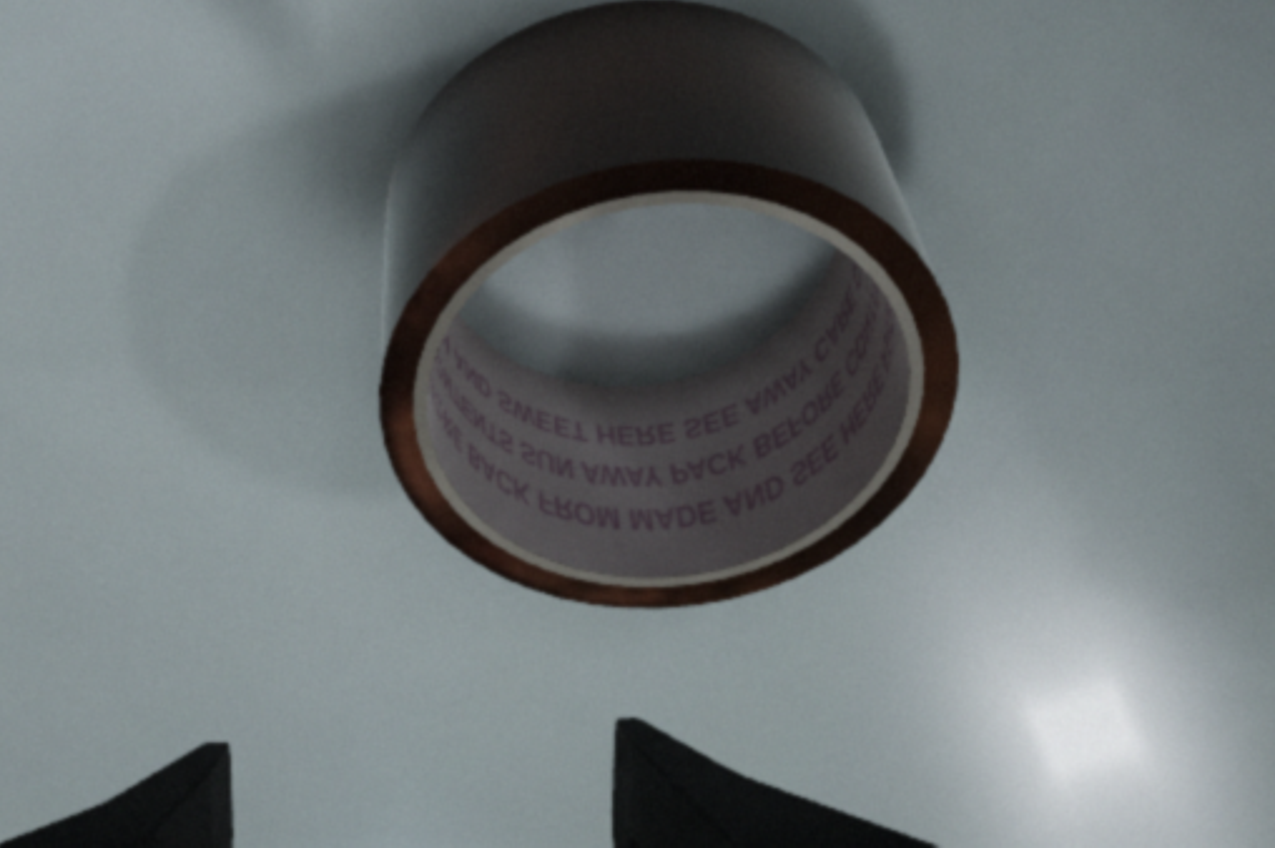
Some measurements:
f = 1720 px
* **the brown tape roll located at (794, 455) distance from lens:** 284 millimeters
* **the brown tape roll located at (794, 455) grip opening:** 81 millimeters
